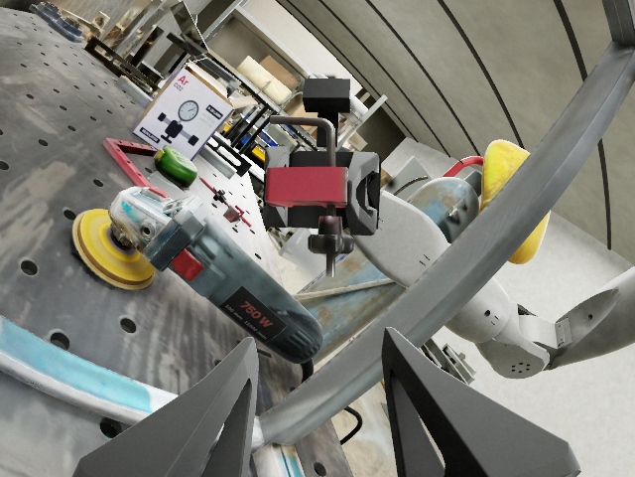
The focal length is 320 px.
Guess how far the black slotted metal bracket near [88, 48] is from the lens. Reply in plain English.
=> Close to 28.6 inches.
From where the camera sits, does the hose near [349, 287] lie nearer than the grey angle grinder near [113, 238]?
=> No.
I'd like the distance from the camera to the green tape measure near [179, 171]. Reply in plain English.
=> About 20.7 inches.
